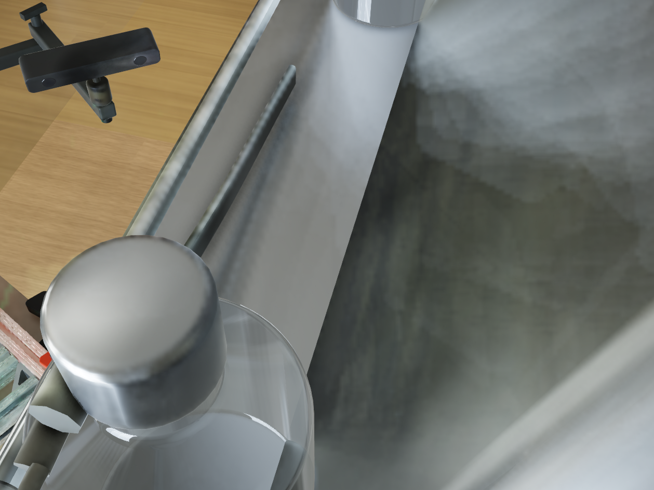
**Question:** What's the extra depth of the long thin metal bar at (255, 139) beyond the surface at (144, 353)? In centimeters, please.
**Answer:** 13.7 centimetres.

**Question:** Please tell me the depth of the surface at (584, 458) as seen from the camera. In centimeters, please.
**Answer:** 10.0 centimetres.

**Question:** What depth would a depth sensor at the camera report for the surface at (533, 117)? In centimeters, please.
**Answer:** 16.2 centimetres.

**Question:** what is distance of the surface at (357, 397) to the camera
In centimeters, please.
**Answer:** 16.6 centimetres.

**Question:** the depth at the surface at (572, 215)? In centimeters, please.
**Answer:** 12.8 centimetres.

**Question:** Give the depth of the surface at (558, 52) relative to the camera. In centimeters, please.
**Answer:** 16.9 centimetres.

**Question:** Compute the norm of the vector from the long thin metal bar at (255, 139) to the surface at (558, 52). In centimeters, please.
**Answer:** 10.4 centimetres.

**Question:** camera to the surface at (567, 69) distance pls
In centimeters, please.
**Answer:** 16.0 centimetres.

